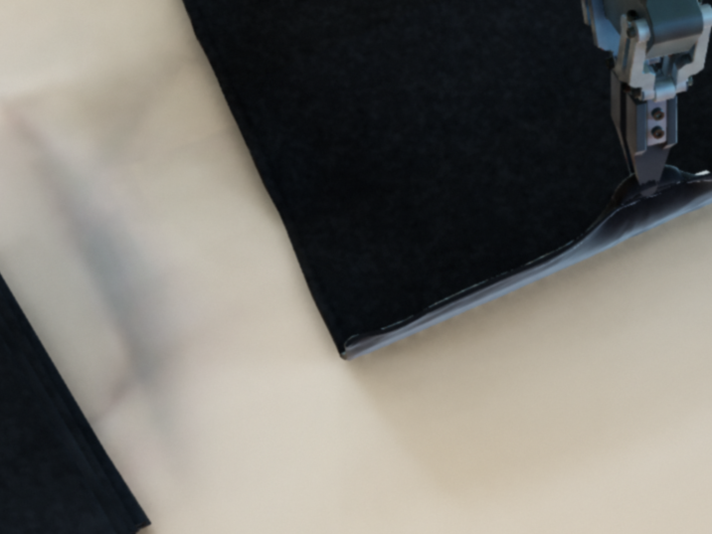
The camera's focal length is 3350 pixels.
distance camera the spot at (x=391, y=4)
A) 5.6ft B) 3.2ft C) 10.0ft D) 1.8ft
A) 5.6ft
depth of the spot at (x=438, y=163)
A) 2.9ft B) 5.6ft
B) 5.6ft
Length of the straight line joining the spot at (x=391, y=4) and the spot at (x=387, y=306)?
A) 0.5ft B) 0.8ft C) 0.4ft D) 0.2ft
A) 0.5ft
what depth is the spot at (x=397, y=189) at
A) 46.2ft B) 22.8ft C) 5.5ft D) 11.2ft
C) 5.5ft
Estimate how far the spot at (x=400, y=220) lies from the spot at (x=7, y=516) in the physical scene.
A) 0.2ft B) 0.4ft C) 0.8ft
C) 0.8ft
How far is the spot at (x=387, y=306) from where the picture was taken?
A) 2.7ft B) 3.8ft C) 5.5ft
C) 5.5ft
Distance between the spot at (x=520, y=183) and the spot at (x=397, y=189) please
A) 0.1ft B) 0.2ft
B) 0.2ft
